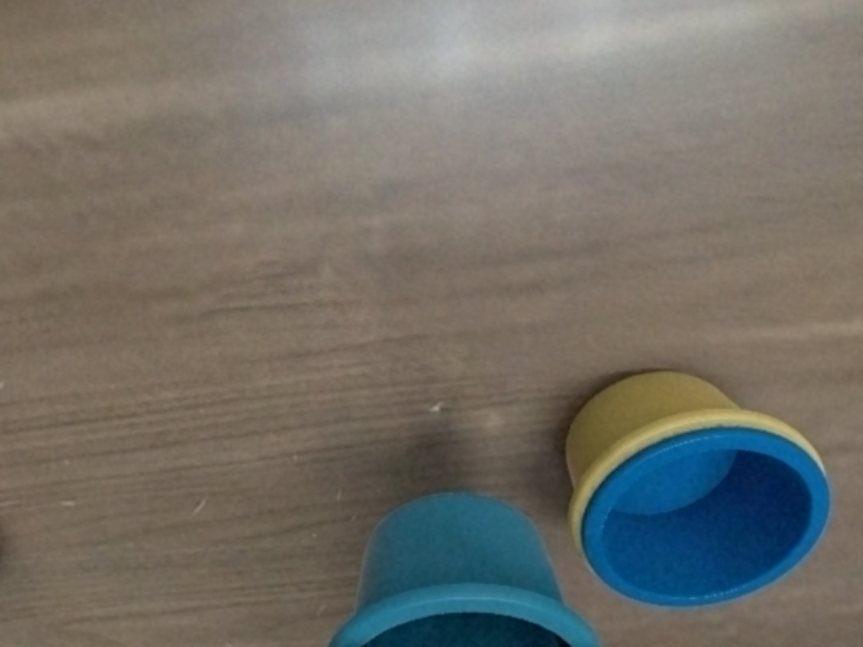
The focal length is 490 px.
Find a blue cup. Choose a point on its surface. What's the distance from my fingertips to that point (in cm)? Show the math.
Where the fingertips would meet: pixel (458, 645), depth ≈ 14.5 cm
Blue cup: pixel (704, 514), depth ≈ 20.5 cm
Ahead = object depth − fingertip depth = 20.5 − 14.5 = 6.0 cm
Right of the fingertips ≈ 10.8 cm
Down from the fingertips ≈ -1.8 cm
Distance = √(ahead² + right² + down²) = √(6.0² + 10.8² + (-1.8)²) = 12.5 cm
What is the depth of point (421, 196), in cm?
16.9
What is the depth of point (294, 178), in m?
0.167
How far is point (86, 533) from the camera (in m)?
0.243
